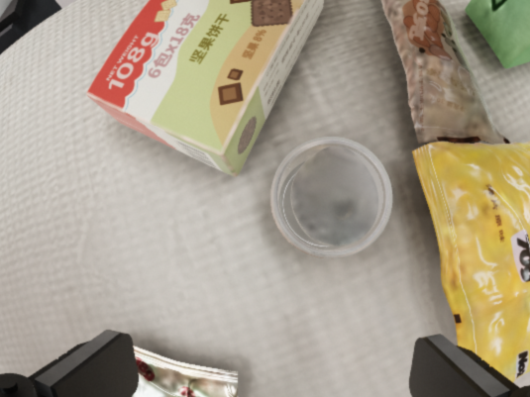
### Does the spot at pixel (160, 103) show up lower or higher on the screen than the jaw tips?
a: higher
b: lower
a

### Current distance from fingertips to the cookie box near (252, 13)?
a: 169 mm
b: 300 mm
a

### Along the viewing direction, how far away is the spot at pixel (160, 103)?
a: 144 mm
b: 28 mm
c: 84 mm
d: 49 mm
a

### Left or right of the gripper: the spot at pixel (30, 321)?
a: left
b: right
a

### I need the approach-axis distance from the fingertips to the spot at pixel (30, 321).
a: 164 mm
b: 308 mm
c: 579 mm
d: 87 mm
d

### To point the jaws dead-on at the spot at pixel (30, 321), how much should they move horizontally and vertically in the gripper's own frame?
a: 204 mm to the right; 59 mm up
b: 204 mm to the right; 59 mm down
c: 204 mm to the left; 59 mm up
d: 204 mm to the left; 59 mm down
d

